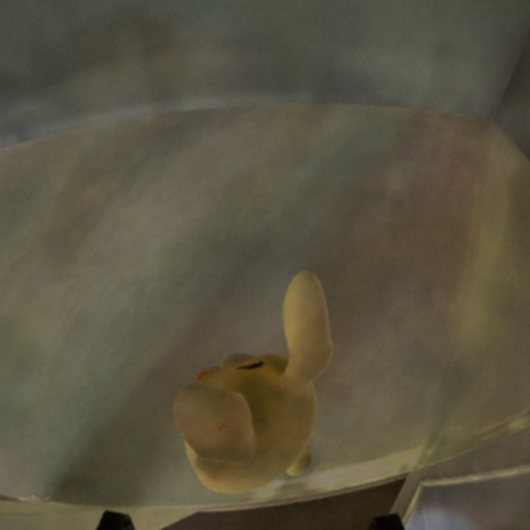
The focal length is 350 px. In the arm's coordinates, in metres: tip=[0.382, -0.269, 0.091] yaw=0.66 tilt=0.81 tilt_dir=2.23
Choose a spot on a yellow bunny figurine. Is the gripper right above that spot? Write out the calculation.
Yellow bunny figurine: pixel (240, 421)
Going straight down, the gripper lands at: (253, 501)
Error right in the picture ~ -0.003 m
Error up in the picture ~ 0.029 m
Picture right, in the arm's axes = (cos(yaw), sin(yaw)) = (cos(0.66), sin(0.66)) = (0.790, 0.613)
Picture up, in the arm's axes = (-sin(yaw), cos(yaw)) = (-0.613, 0.790)
Move = error right * picture right + error up * picture up = -0.003 * (0.790, 0.613) + 0.029 * (-0.613, 0.790) = (-0.020, 0.021) m
Goal = tip + move = (0.382, -0.269) + (-0.020, 0.021) = (0.362, -0.248) m
Distance to move = sqrt((-0.020)**2 + 0.021**2) = 0.029 m
Lined up (within 0.02 m)? 0.029 >= 0.02, so no
